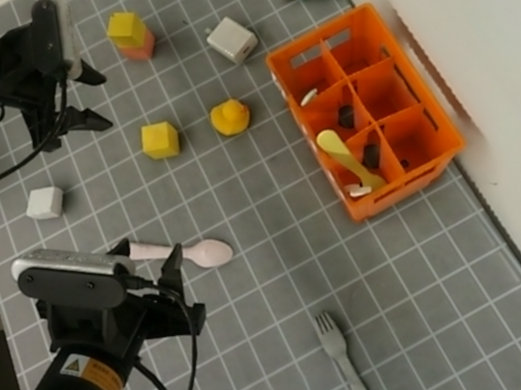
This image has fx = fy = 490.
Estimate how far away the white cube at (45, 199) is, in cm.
64.8
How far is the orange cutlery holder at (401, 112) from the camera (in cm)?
56.4
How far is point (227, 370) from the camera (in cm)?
58.3
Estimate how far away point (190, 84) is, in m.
0.694
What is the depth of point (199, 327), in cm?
41.8
